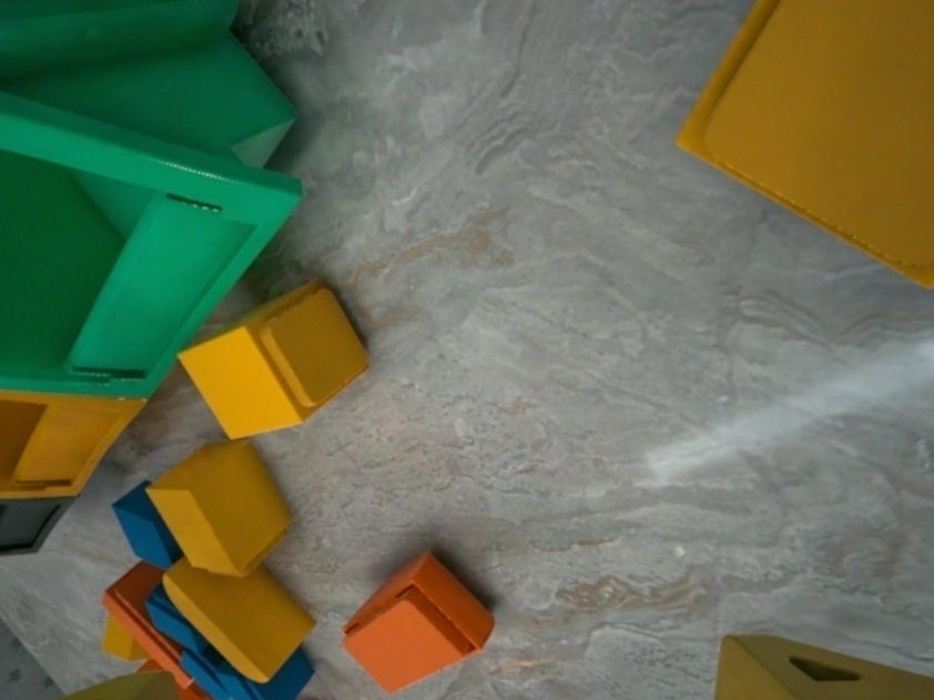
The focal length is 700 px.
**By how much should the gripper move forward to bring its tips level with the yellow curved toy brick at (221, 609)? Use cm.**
17.7 cm

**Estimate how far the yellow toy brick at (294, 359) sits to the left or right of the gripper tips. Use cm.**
left by 4.1 cm

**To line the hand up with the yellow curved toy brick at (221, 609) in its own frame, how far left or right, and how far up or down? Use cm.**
left by 9.7 cm; down by 14.7 cm

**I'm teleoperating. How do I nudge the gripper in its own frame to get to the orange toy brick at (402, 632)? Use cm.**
left by 1.5 cm; down by 10.4 cm; forward by 11.6 cm

